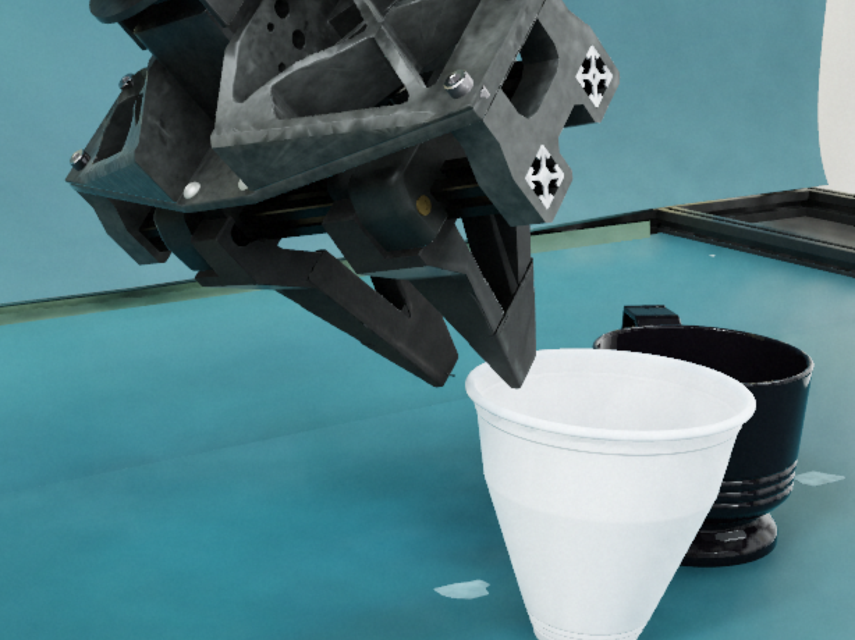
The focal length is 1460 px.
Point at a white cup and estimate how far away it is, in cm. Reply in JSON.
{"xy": [623, 436], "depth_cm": 37.7}
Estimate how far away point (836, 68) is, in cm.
131.7
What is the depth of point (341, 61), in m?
0.328
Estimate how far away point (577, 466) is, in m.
0.387
